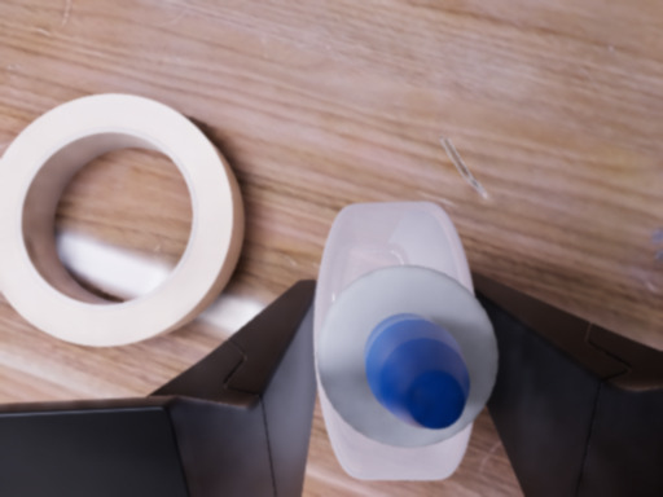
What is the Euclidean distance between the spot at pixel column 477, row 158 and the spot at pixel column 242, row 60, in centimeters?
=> About 13.0cm.
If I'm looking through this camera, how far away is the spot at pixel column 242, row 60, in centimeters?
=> About 24.6cm.
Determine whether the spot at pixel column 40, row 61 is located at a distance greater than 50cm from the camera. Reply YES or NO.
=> NO.
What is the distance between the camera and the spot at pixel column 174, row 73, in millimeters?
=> About 247mm.
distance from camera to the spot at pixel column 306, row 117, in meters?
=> About 0.242m.
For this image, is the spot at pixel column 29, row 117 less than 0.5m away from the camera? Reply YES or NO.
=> YES.
